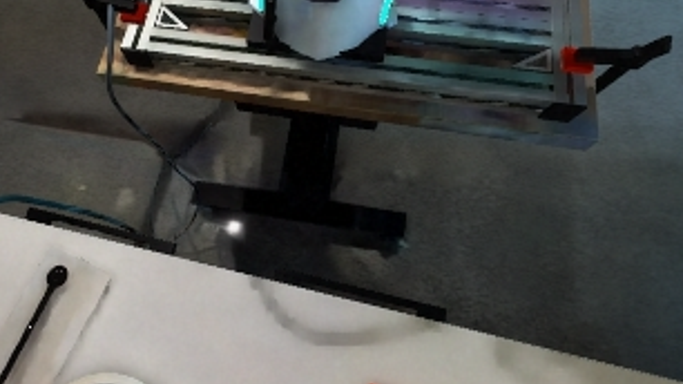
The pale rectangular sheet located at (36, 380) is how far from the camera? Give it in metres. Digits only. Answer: 0.38
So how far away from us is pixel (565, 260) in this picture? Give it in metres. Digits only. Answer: 1.42
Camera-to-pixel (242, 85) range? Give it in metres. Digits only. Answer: 0.54
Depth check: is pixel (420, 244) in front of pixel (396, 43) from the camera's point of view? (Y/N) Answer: N
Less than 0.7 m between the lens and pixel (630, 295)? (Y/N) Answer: N
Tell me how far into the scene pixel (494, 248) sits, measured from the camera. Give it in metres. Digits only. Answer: 1.40
